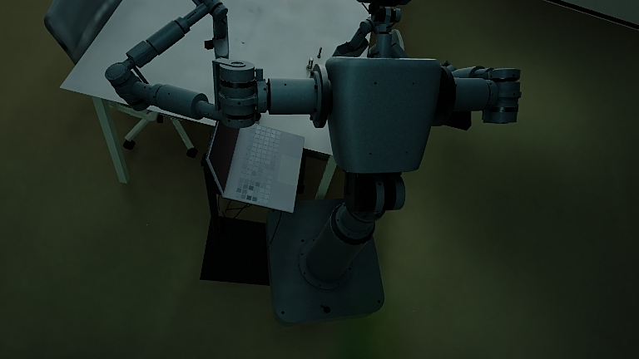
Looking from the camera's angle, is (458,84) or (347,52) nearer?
(458,84)

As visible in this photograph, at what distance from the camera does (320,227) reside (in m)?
1.919

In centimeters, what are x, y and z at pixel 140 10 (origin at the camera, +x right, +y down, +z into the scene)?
(-82.1, -77.5, 184.5)

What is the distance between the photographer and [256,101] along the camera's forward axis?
39.52 inches

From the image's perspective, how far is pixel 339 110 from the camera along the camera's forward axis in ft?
3.343

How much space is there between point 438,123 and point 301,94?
1.311ft

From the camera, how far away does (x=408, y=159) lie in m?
1.082

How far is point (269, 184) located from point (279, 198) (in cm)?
6.0

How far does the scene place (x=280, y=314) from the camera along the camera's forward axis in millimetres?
1707

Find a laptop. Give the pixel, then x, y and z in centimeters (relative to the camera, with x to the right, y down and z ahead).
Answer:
[265,165], at (-18.6, -4.8, 139.5)

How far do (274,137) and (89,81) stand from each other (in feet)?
2.691

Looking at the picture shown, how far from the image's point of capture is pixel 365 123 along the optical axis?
3.356 feet

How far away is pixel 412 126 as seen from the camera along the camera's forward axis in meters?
1.054

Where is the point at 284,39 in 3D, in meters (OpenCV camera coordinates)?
(-0.168, -0.667, 1.919)

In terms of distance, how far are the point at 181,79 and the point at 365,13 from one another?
1015 mm

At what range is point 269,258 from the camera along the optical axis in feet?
5.929

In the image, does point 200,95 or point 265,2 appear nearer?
point 200,95
